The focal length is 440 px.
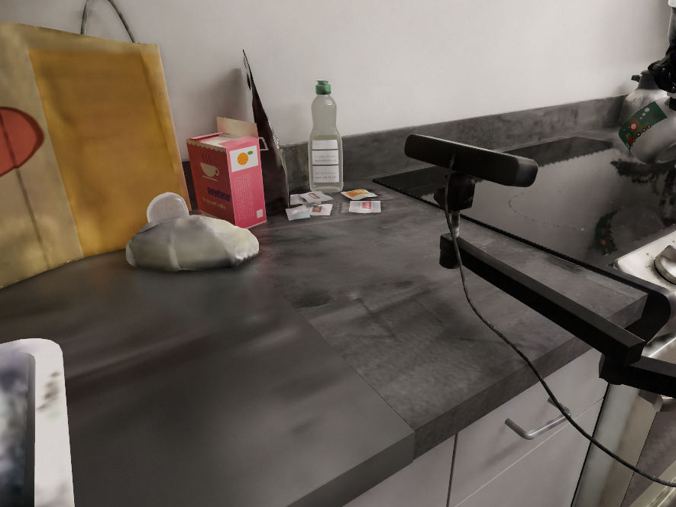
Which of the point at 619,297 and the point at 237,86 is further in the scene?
the point at 237,86

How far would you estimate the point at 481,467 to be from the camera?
51.4cm

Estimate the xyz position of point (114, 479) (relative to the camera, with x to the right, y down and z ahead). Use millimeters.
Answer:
(-168, 170, 336)

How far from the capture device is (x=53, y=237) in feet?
2.104

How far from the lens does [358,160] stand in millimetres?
1012

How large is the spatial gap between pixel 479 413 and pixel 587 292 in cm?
25.0

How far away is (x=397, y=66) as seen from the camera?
39.60 inches

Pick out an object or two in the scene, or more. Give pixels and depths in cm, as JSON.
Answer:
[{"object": "plastic bag", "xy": [169, 237], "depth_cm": 60.7}, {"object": "dish soap bottle", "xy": [325, 175], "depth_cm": 91.1}, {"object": "pink box", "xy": [229, 155], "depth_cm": 69.3}]

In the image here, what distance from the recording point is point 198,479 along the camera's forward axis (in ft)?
1.096

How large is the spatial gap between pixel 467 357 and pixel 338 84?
27.47 inches

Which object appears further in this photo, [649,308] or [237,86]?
[237,86]

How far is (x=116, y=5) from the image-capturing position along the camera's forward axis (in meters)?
0.662

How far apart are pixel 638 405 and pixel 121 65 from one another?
900 mm

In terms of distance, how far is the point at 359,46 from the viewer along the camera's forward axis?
3.069ft

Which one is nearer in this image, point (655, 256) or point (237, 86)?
point (655, 256)

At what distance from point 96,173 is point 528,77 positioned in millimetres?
1172

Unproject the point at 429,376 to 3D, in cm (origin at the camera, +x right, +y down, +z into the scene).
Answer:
(8.9, 11.9, 42.7)

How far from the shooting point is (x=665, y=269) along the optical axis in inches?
23.62
